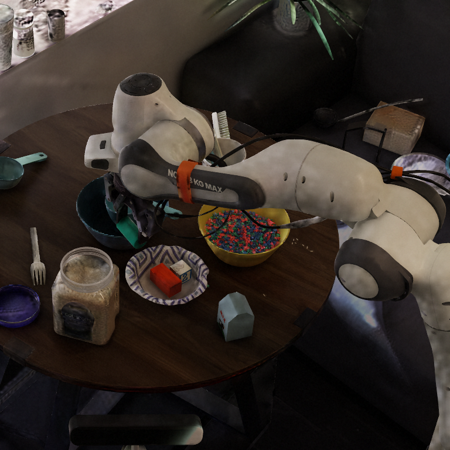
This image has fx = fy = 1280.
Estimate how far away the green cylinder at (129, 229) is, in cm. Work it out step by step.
Real size: about 6.4 cm
Edge pixels: (120, 219), (143, 245)
Size in pixels = sqrt((143 - 120)^2 + (245 - 219)^2) = 35 px
Distance = focal length * real size / size in pixels = 1280 * 6.4 / 35 = 234.1 cm
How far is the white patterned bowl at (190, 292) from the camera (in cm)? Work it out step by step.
Real size: about 14.9 cm
Edge pixels: (125, 273), (206, 277)
Size in pixels = sqrt((206 - 125)^2 + (277 - 273)^2) = 81 px
Distance = focal length * real size / size in pixels = 1280 * 14.9 / 81 = 235.5 cm
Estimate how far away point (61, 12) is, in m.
3.18
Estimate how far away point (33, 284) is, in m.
2.38
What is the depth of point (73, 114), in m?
2.73
